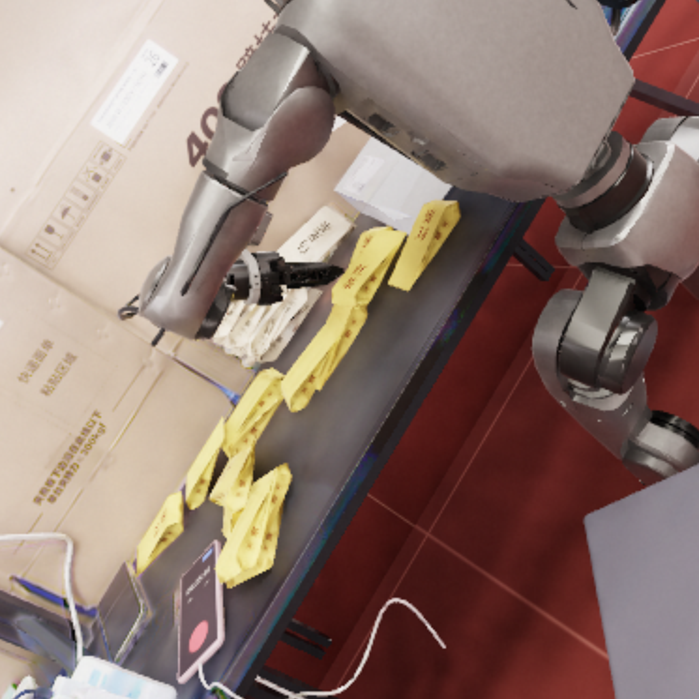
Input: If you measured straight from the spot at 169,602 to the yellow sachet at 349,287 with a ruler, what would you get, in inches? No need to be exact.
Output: About 18 inches.
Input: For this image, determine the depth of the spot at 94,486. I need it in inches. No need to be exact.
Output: The camera is 42 inches from the spot at 94,486.
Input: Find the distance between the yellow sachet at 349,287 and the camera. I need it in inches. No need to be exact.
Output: Roughly 38 inches from the viewpoint.
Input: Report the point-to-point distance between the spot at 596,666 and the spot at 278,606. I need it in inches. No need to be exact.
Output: Around 32 inches.
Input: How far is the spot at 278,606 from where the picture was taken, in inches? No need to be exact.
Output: It's 30 inches away.
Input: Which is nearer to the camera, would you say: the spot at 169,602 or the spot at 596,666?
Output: The spot at 169,602 is in front.
